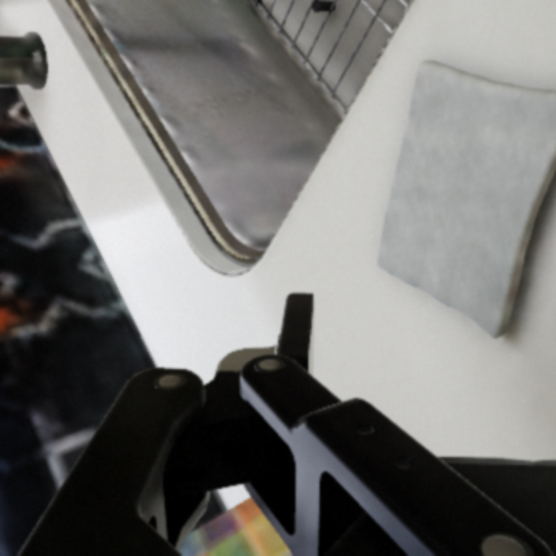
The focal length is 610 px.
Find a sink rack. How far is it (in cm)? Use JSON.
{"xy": [317, 8], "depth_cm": 62.9}
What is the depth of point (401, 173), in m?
0.286
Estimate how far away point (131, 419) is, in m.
0.099
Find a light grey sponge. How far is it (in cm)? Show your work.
Pixel: (492, 166)
Opposite edges: (447, 304), (500, 81)
Apparent size = sqrt((500 - 447)^2 + (304 - 81)^2) = 229 px
Real size: about 9.9 cm
Distance from the camera = focal length * real size / apparent size = 610 * 9.9 / 229 = 26.4 cm
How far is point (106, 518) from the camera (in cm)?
7.9
